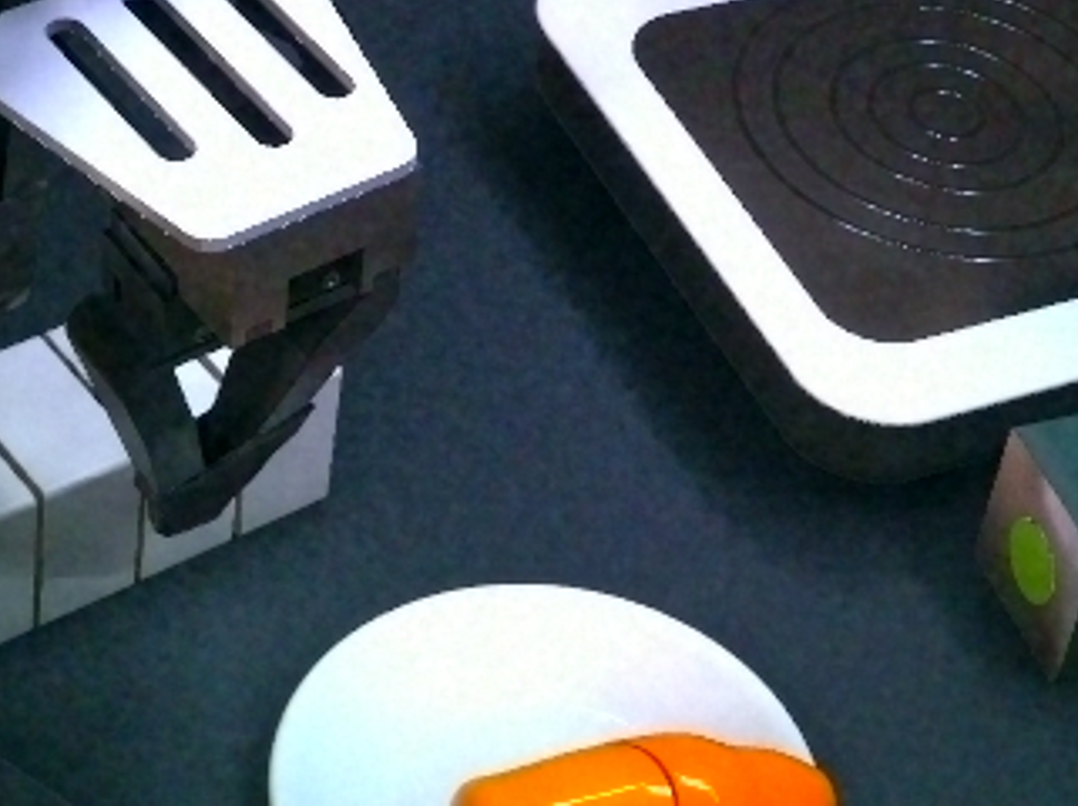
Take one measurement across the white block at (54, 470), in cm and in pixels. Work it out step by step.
True size ≈ 5.0 cm
Edge pixels: (7, 349), (104, 597)
Size in the image = √((104 - 7)² + (597 - 349)²) = 266 px
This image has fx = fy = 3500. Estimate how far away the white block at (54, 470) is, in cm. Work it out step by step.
Distance from the camera = focal length × true size / size in the image = 3500 × 5.0 / 266 = 65.8 cm
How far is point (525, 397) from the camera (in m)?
0.72
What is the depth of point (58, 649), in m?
0.65
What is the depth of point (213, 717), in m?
0.65
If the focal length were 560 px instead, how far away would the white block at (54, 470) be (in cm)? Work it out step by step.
Distance from the camera = focal length × true size / size in the image = 560 × 5.0 / 266 = 10.5 cm
